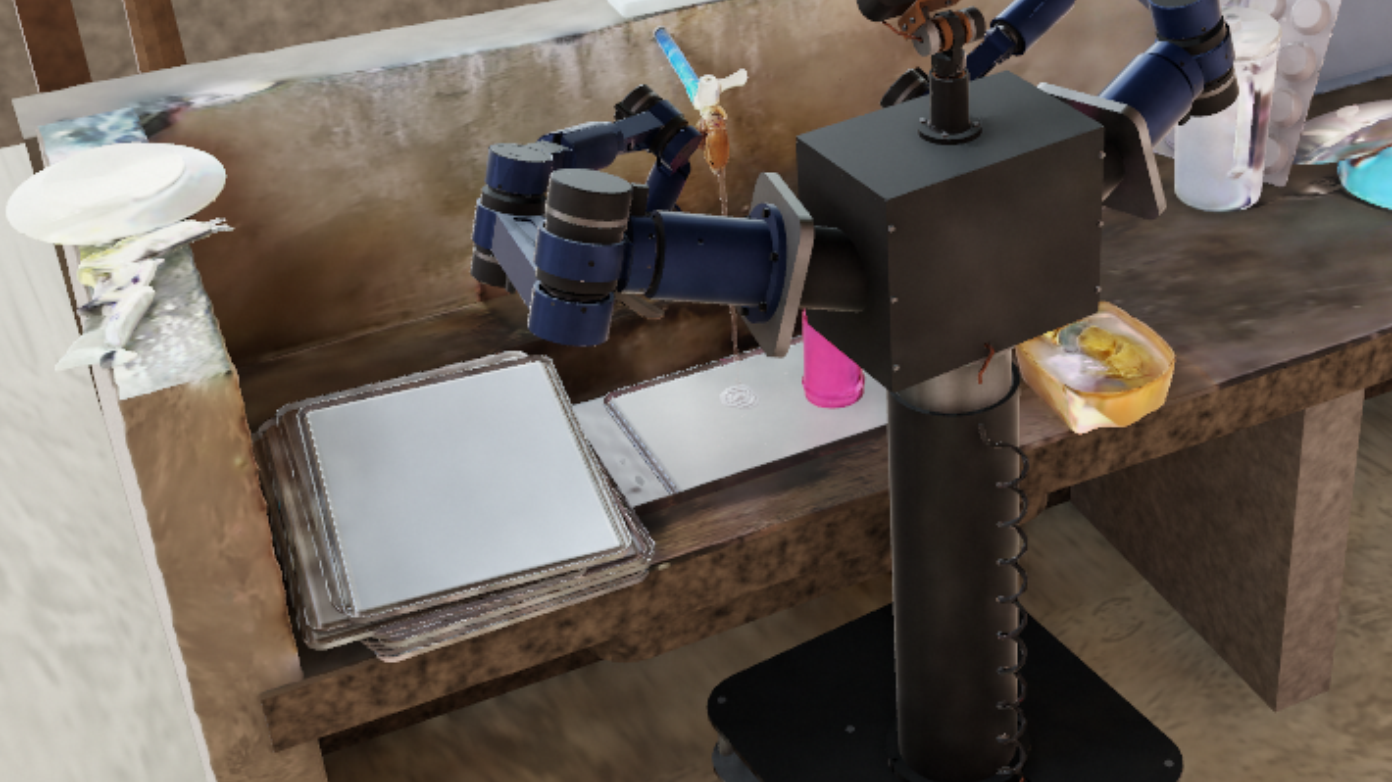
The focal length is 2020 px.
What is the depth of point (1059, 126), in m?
2.217
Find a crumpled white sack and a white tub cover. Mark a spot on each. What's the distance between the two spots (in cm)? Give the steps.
Crumpled white sack: at (116, 275), depth ≈ 219.6 cm
White tub cover: at (181, 175), depth ≈ 238.7 cm
Difference across the image ≈ 12.2 cm
Depth difference = 238.7 − 219.6 = 19.1 cm
Straight-line distance = √(difference across the image² + depth difference²) = √(12.2² + 19.1²) = 22.7 cm
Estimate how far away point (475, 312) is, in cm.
294.0
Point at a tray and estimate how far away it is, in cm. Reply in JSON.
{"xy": [298, 445], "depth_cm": 256.5}
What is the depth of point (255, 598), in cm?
220.1
